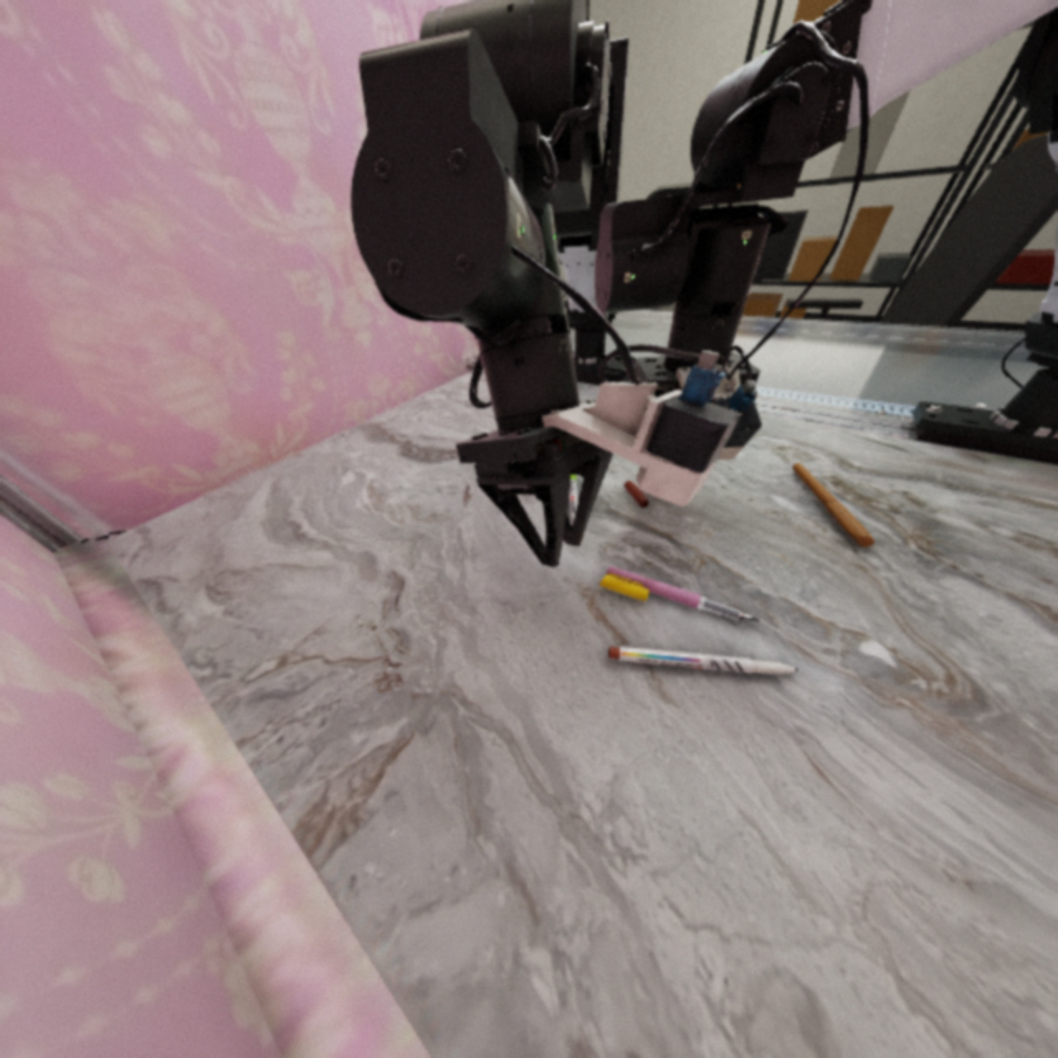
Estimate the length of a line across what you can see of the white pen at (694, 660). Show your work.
True span ≈ 13.1 cm
Endpoints: (608, 652), (798, 670)
Span in pixels = √((798 - 608)² + (670 - 652)²) = 191 px
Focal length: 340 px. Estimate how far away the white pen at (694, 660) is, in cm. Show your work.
Depth = focal length · true span / span in pixels = 340 · 13.1 / 191 = 23.3 cm
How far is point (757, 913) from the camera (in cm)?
16.2
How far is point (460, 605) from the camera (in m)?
0.30
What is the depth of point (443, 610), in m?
0.30
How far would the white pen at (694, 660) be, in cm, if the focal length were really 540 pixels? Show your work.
Depth = focal length · true span / span in pixels = 540 · 13.1 / 191 = 37.0 cm
